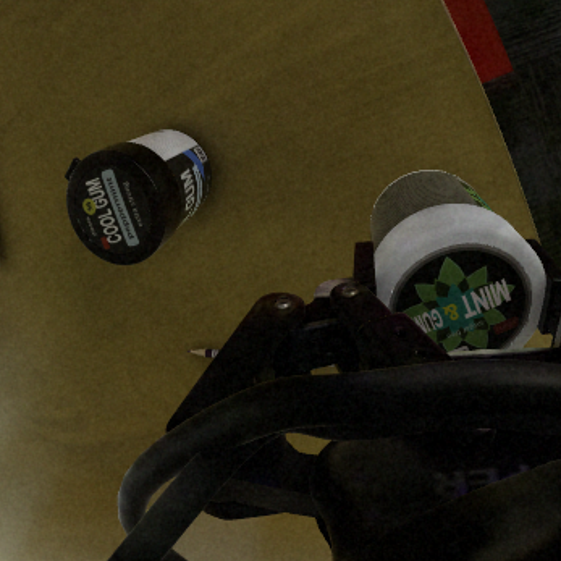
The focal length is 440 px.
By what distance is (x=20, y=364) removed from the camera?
42.1 centimetres

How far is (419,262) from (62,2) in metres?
0.305

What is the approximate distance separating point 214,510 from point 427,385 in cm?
6.9

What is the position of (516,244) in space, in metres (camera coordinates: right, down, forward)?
(0.071, -0.010, 0.117)

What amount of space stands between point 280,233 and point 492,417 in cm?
26.2

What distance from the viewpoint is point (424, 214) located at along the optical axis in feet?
0.439

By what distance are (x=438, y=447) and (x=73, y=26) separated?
0.329 metres

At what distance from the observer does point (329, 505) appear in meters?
0.066

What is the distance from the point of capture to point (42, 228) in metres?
0.332

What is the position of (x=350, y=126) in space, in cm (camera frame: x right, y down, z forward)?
(4.1, -9.4, 25.3)

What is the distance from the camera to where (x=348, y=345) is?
0.401 ft

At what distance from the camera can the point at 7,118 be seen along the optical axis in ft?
0.962

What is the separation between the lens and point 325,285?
138 millimetres

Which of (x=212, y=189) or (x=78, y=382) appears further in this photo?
(x=78, y=382)

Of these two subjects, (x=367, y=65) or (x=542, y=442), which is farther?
(x=367, y=65)

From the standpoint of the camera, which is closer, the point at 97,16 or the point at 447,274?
the point at 447,274

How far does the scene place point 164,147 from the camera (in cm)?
23.5
